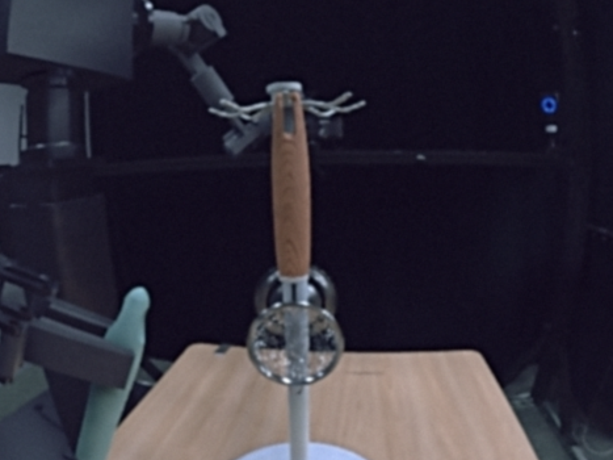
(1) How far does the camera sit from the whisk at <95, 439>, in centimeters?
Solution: 17.6 cm
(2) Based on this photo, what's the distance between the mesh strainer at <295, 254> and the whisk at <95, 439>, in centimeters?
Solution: 17.6 cm
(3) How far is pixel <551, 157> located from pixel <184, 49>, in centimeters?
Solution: 129.8 cm
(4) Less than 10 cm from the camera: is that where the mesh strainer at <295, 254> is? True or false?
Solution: false
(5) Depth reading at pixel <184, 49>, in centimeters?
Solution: 90.5 cm
